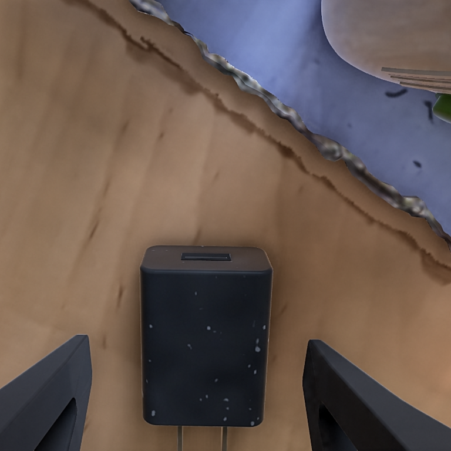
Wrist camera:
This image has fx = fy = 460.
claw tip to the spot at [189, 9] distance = 84 millimetres
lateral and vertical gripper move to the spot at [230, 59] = 8 millimetres to the right and 66 millimetres up
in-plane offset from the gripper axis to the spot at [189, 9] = 2 millimetres to the left and 77 millimetres up
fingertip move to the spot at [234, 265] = 9 millimetres to the right, 21 millimetres up and 9 millimetres forward
